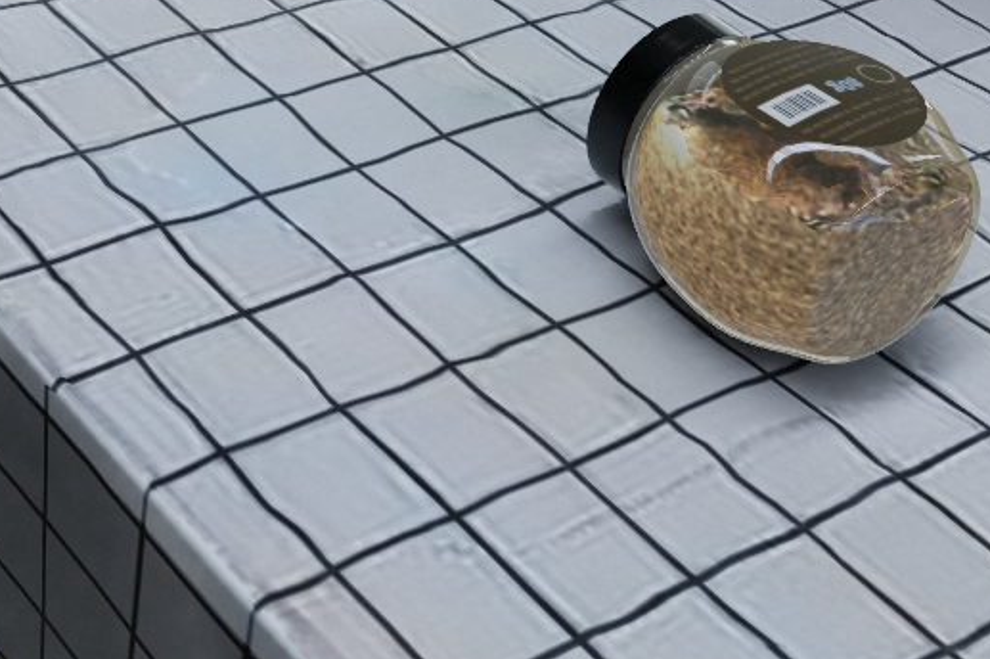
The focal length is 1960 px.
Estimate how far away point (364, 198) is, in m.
0.612
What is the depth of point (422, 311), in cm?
56.6
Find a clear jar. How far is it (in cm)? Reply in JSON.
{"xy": [807, 259], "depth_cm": 52.0}
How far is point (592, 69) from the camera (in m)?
0.689
